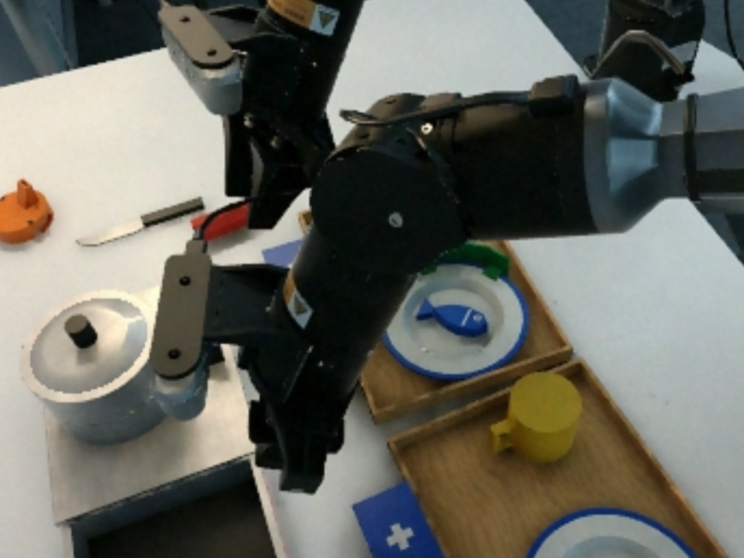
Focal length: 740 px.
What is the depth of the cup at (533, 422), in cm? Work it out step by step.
Actual size ≈ 6.5 cm
Opposite edges: (525, 458), (546, 372)
Size in pixels = √((546 − 525)² + (458 − 372)²) = 89 px
Distance from the camera = focal length × actual size / size in pixels = 740 × 6.5 / 89 = 54.0 cm
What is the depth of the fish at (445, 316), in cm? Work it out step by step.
Actual size ≈ 6.1 cm
Opposite edges: (417, 311), (488, 325)
Size in pixels = √((488 − 417)² + (325 − 311)²) = 72 px
Distance from the camera = focal length × actual size / size in pixels = 740 × 6.1 / 72 = 62.7 cm
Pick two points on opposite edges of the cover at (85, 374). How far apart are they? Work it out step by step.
Actual size ≈ 9.8 cm
Opposite edges: (82, 426), (90, 292)
Size in pixels = √((90 − 82)² + (426 − 292)²) = 134 px
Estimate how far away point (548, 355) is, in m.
0.586
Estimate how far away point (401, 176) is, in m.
0.277
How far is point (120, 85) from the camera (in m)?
0.882
